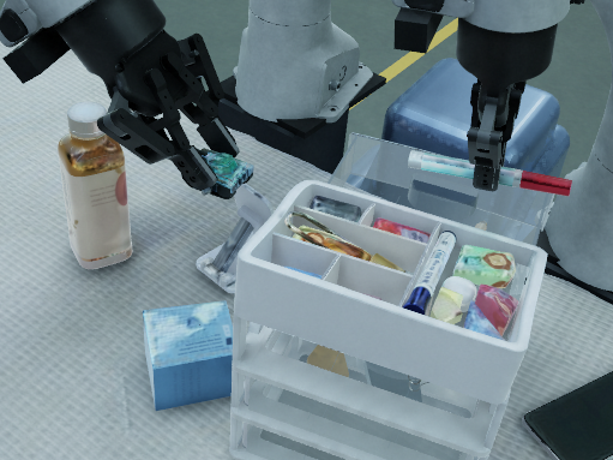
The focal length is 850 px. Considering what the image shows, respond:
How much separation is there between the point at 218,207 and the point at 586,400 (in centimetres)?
47.4

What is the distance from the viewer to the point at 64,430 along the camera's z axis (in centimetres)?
78.2

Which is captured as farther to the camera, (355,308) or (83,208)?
(83,208)

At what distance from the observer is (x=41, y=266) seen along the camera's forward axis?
3.084 ft

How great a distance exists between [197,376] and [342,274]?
0.206 metres

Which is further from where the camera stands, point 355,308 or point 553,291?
point 553,291

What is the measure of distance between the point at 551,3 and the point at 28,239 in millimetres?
639

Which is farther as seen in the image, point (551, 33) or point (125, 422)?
point (125, 422)

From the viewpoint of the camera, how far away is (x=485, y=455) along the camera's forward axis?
2.120ft

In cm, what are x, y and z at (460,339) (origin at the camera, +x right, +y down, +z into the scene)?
(10.5, 7.5, 58.2)

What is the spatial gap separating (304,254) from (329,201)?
0.275 feet

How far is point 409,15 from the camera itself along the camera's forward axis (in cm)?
63.5

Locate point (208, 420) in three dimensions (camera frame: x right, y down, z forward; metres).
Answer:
(-0.092, 0.179, 0.801)

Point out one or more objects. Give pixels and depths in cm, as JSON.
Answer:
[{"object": "marker", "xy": [449, 162], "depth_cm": 75.8}, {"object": "blue box", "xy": [192, 332], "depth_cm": 80.0}, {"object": "black phone", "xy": [590, 436], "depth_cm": 80.9}, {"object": "drink bottle", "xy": [89, 237], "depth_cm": 90.6}]

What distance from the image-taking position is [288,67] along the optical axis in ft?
3.750

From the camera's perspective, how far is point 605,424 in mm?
821

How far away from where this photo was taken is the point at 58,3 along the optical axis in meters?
0.621

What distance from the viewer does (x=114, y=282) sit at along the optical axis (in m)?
0.929
